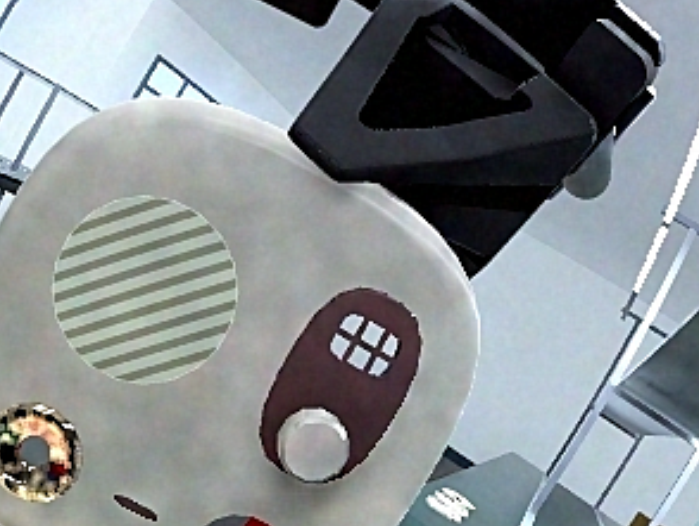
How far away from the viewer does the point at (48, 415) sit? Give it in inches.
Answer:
Somewhere near 5 in.
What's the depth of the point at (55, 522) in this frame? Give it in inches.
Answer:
5 in, roughly.
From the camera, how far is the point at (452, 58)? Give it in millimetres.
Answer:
About 172 mm from the camera.
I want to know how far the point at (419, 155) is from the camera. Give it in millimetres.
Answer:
The depth is 140 mm.
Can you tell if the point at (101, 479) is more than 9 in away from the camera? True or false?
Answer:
False
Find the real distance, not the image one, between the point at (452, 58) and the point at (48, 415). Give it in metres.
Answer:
approx 0.13 m
